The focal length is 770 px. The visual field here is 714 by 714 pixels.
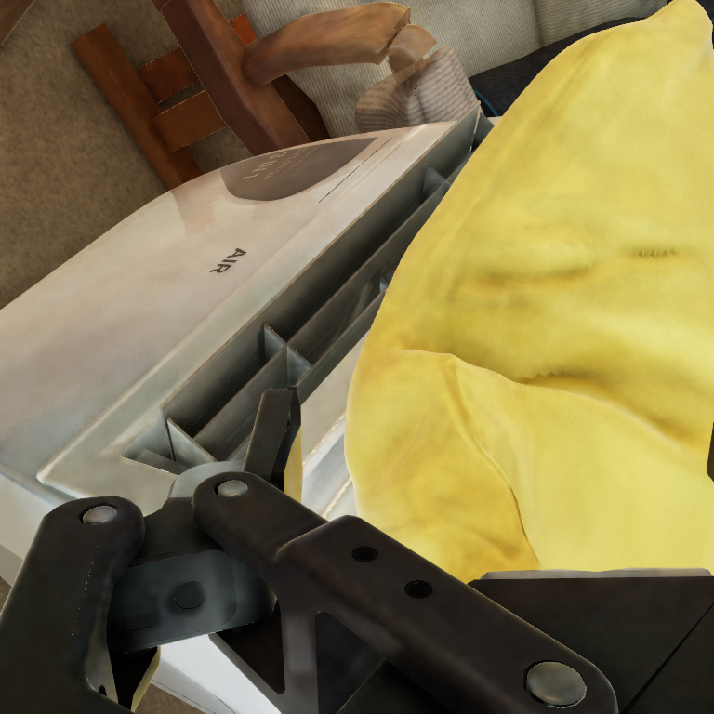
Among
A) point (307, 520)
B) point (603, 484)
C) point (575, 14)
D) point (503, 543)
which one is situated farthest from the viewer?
point (575, 14)

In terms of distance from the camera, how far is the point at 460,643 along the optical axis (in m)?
0.08

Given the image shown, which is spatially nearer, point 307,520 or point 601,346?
point 307,520

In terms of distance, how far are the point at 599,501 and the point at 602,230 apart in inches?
4.10

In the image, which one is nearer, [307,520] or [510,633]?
[510,633]

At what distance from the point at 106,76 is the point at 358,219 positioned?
0.80 meters

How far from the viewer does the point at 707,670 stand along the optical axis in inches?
3.26

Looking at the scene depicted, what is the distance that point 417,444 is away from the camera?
0.812 ft

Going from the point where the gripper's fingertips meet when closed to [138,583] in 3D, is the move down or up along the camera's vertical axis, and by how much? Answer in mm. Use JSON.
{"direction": "down", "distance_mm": 23}

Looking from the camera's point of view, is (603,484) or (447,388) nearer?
(447,388)

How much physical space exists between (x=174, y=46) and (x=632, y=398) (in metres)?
1.13

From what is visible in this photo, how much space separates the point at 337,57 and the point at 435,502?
2.192 ft

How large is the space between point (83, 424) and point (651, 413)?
0.33 meters

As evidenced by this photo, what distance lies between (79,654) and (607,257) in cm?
25.8

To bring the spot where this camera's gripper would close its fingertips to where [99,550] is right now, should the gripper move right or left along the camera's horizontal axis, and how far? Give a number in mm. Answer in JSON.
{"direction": "left", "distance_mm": 65}

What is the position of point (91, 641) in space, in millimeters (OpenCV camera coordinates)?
(-30, 32, 87)

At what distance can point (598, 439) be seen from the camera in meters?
0.28

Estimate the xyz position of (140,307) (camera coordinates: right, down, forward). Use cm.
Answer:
(-16.5, -3.8, 58.7)

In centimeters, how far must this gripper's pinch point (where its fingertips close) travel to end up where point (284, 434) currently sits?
5.8

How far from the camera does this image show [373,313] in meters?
0.48

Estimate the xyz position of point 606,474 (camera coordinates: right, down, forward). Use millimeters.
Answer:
(92, 43, 283)

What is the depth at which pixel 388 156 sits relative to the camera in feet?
2.12

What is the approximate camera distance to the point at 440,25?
3.302ft

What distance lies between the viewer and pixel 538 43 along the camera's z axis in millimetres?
1190

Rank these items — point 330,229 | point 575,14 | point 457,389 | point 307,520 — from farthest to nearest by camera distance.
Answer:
point 575,14 > point 330,229 > point 457,389 > point 307,520

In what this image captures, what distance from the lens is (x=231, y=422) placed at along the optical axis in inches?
16.64

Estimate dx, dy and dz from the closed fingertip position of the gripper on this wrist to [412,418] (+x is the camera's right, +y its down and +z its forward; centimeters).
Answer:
(-1.2, 1.2, 8.9)
